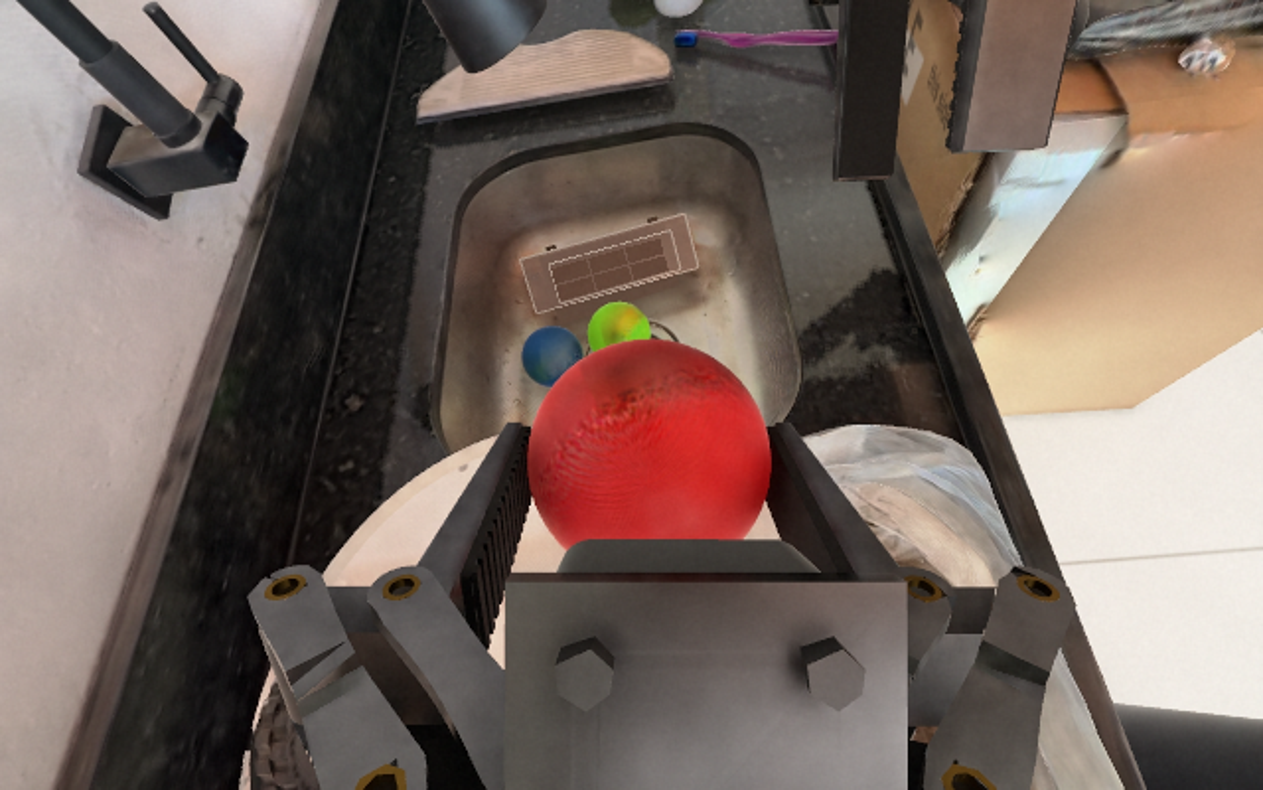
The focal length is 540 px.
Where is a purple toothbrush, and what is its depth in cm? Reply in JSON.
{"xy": [808, 36], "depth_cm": 56.8}
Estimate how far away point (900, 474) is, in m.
0.334
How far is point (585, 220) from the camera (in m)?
0.689
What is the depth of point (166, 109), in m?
0.314
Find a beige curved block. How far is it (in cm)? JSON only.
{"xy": [539, 66], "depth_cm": 62.1}
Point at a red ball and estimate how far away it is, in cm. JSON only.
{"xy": [660, 474], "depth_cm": 12.6}
